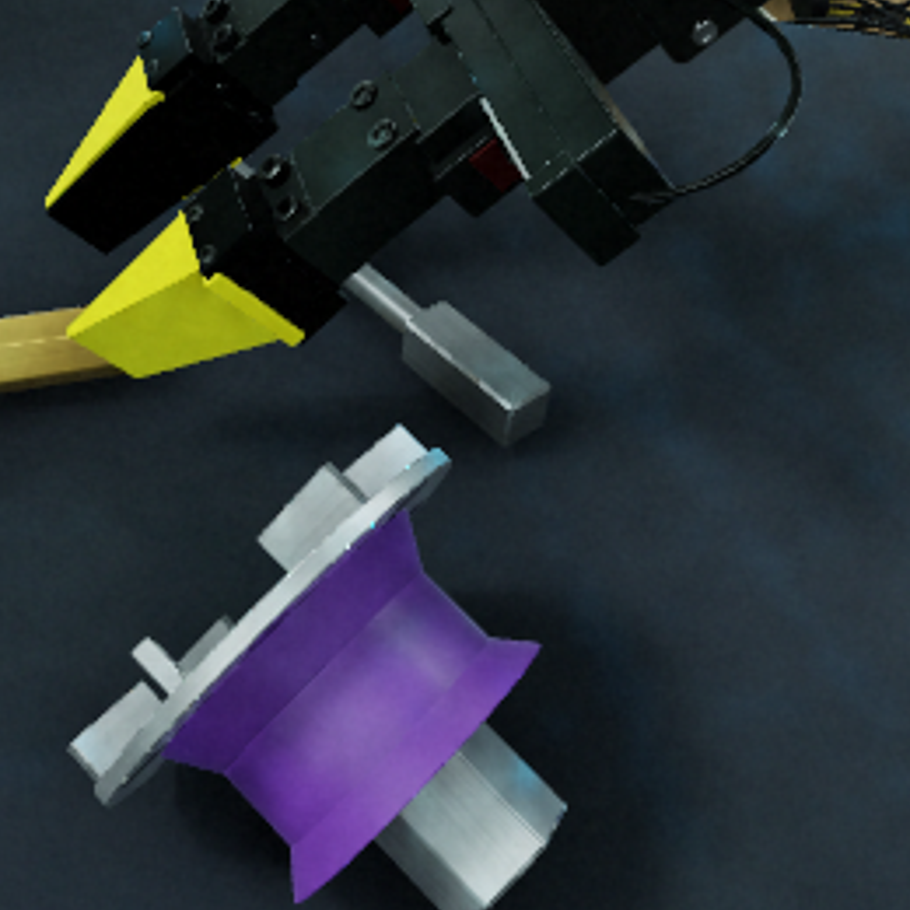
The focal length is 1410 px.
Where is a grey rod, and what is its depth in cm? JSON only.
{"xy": [446, 334], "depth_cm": 29.8}
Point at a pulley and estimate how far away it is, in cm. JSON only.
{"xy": [327, 670], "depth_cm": 19.3}
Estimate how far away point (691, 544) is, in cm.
27.7
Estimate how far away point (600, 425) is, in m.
0.300
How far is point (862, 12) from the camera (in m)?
1.985
